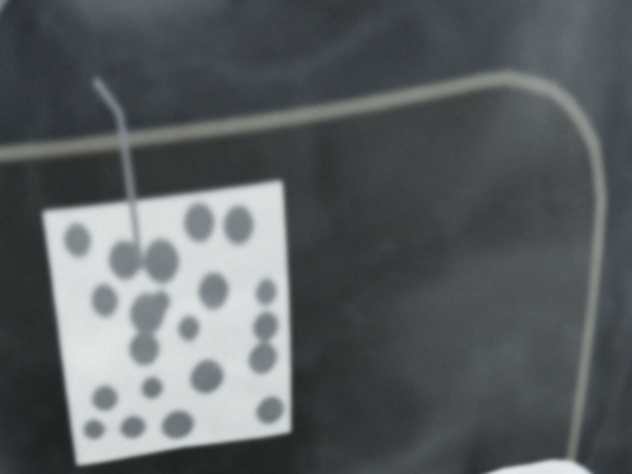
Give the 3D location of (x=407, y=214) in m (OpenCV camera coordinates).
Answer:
(0.006, -0.001, 0.082)

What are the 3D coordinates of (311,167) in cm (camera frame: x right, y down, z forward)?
(0.0, -0.4, 8.1)

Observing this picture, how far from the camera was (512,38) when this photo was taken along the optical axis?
0.08 meters

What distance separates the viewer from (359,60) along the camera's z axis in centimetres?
8.1

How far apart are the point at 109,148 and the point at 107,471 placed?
0.066 ft

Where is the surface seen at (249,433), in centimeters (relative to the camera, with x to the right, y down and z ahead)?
(-0.4, 1.2, 8.5)

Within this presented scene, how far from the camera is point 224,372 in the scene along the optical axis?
0.271ft

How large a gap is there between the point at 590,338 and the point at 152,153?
0.03 m

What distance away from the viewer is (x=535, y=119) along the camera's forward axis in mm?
83

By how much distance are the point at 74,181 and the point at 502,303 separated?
0.03 m

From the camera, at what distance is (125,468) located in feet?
0.28

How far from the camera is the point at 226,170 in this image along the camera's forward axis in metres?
0.08

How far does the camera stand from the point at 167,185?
0.264 ft

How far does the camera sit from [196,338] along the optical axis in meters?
0.08

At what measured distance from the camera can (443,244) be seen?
83mm
